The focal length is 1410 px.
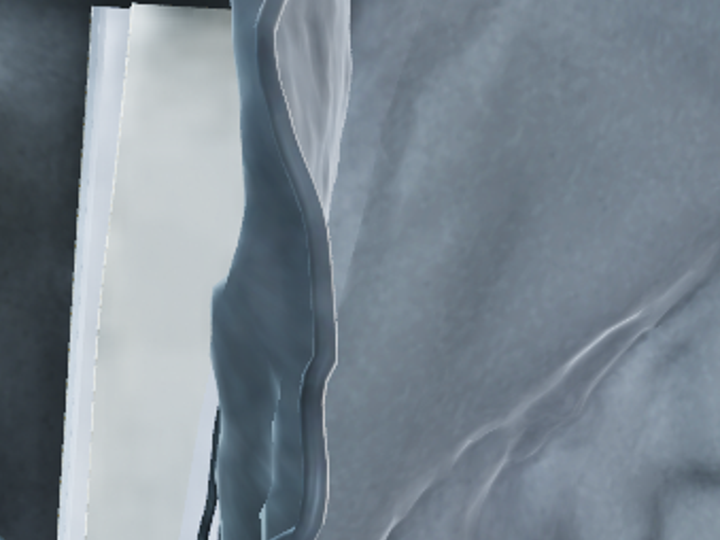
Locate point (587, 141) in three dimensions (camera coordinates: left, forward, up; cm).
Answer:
(-4.9, 31.1, 2.8)

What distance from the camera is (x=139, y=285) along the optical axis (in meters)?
0.326

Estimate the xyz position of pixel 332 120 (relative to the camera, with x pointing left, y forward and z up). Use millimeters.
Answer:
(4, 221, 23)

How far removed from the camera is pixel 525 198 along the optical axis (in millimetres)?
306

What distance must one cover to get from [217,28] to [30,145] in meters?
0.051

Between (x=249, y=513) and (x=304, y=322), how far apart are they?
0.85 inches

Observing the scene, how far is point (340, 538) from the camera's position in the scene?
0.295 metres

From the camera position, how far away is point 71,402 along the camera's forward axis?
13.01 inches

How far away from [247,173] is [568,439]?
0.215m

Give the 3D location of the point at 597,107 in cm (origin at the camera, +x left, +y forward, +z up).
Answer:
(-5.2, 31.0, 3.5)

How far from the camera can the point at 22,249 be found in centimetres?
32.5

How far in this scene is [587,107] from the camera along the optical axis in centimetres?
30.9

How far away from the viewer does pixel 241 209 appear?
34.0cm

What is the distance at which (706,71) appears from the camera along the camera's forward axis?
32.5 cm

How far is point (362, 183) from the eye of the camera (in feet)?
0.920
